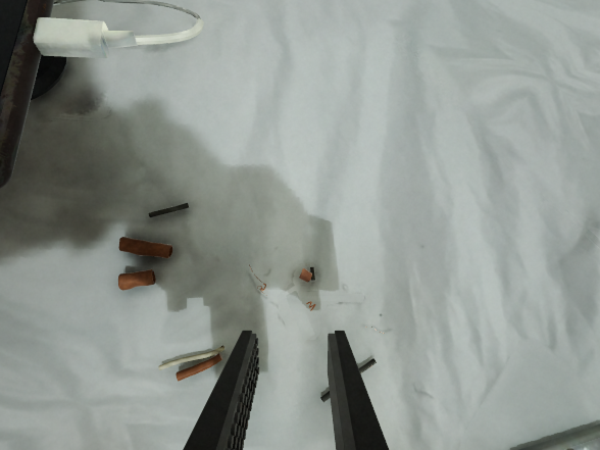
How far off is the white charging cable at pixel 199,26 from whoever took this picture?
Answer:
Approx. 14 centimeters
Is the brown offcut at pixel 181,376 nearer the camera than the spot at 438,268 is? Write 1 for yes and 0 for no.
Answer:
1
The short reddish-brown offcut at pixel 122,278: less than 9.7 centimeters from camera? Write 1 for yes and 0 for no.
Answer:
0
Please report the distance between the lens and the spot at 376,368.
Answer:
Approx. 18 centimeters
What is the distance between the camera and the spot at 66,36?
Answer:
Approx. 11 centimeters
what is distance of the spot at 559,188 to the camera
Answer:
Approx. 24 centimeters
